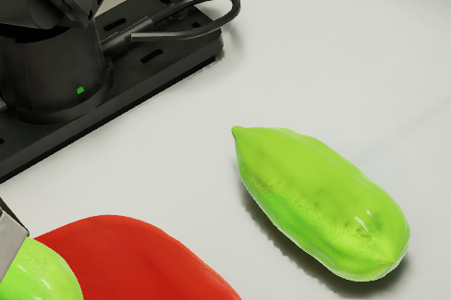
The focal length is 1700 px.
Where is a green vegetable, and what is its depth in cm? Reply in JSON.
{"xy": [323, 178], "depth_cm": 85.1}
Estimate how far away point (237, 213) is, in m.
0.911
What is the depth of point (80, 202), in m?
0.938
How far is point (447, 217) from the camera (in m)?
0.882
